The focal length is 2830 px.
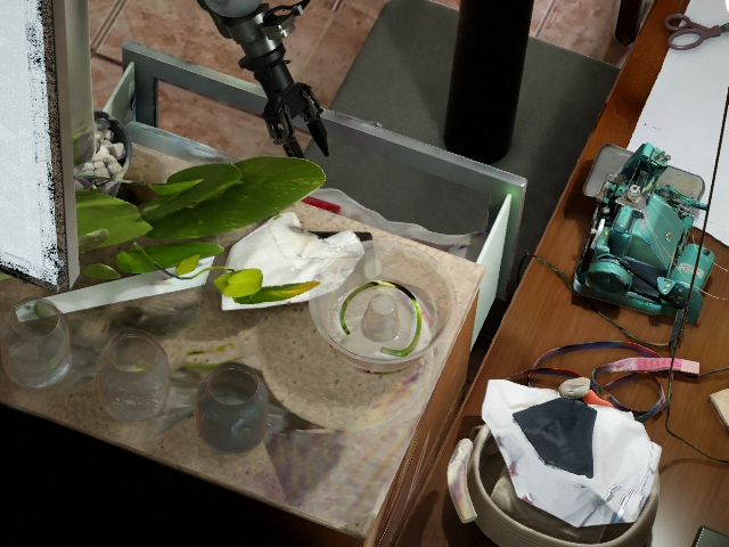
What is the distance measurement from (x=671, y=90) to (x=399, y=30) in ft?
2.77

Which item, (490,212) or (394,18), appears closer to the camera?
(490,212)

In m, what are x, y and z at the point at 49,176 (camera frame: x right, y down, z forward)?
(-0.404, -0.125, 3.631)

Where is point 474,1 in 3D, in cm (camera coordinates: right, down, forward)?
(19.2, -47.4, 494.1)

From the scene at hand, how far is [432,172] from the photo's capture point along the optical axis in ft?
14.84

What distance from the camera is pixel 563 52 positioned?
5470 millimetres

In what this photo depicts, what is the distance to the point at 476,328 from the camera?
4.64 meters

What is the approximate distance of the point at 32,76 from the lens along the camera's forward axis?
11.388ft

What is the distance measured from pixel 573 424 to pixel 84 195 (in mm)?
812

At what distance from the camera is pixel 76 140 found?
422.1cm

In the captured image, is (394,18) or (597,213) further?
(394,18)

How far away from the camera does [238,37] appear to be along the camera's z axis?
4.33m

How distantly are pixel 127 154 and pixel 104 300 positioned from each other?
0.23 metres

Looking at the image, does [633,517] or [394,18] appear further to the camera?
[394,18]

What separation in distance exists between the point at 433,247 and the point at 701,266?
1.399 ft

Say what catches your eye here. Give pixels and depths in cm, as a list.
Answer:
- green overlock sewing machine (619, 244): 442.7 cm
- potted plant (202, 199): 425.8 cm
- dark folded fabric (564, 438): 426.7 cm
- glass jar (31, 347): 409.0 cm
- white cloth (611, 501): 421.6 cm

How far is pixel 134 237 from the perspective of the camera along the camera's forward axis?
4206 millimetres

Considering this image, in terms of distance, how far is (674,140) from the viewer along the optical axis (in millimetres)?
4724
